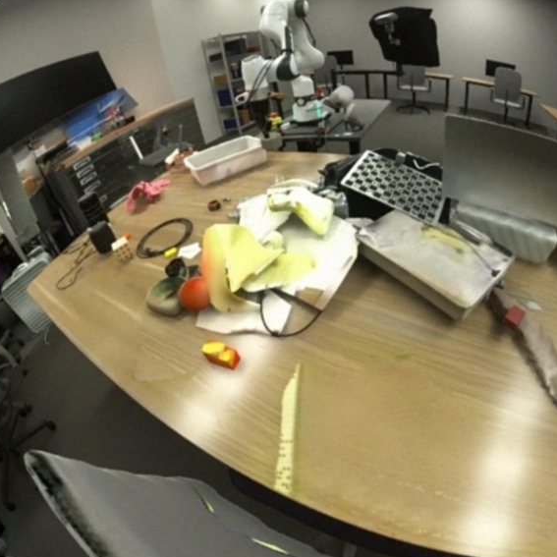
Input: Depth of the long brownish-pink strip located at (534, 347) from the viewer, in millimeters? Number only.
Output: 393
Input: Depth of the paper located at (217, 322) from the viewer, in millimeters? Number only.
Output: 639
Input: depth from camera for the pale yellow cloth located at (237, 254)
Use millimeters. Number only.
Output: 619
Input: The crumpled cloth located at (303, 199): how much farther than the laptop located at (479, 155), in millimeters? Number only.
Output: 223
